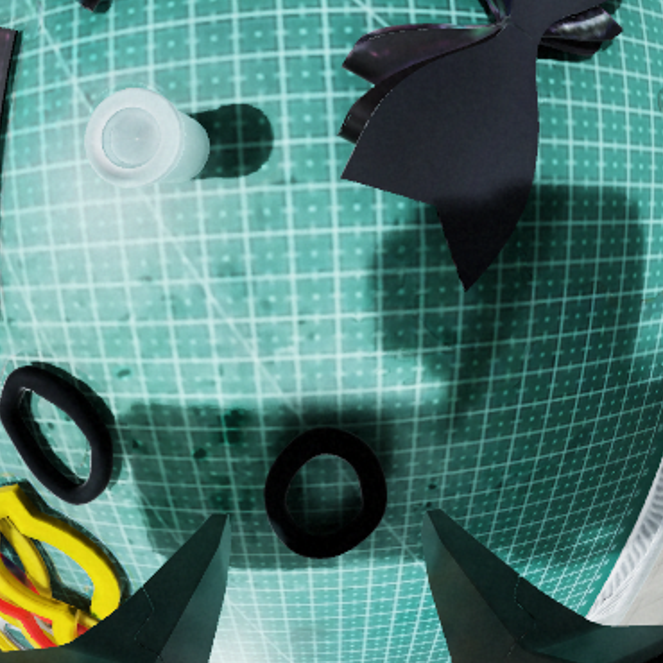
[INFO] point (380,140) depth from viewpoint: 6.9 cm
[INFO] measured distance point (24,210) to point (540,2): 12.7 cm
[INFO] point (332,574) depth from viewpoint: 13.8 cm
